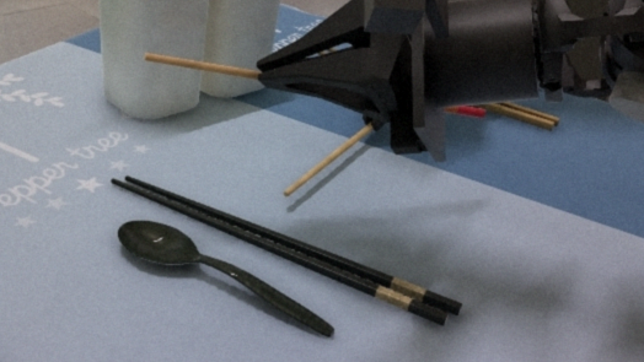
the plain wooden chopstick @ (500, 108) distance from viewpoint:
69.2 centimetres
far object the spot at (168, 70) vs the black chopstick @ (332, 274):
the spot at (168, 70)
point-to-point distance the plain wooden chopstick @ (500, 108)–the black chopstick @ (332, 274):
30.7 centimetres
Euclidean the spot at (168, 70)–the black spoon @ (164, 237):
16.6 centimetres
